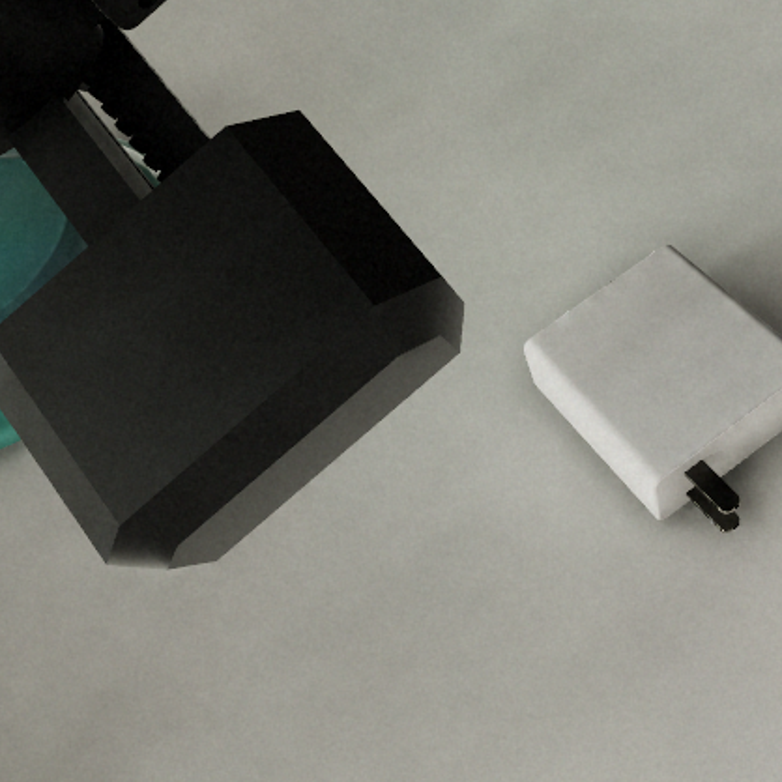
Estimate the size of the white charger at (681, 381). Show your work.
Actual span ≈ 6.6 cm
Opposite edges: (598, 290), (748, 454)
Apparent span = sqrt((748 - 598)^2 + (454 - 290)^2) = 222 px
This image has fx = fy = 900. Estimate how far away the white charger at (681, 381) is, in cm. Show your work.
Distance = focal length * actual span / apparent span = 900 * 6.6 / 222 = 26.8 cm
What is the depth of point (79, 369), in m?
0.120
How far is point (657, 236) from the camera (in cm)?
31.6
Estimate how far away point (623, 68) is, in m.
0.370
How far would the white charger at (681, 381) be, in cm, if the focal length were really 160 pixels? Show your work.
Distance = focal length * actual span / apparent span = 160 * 6.6 / 222 = 4.8 cm
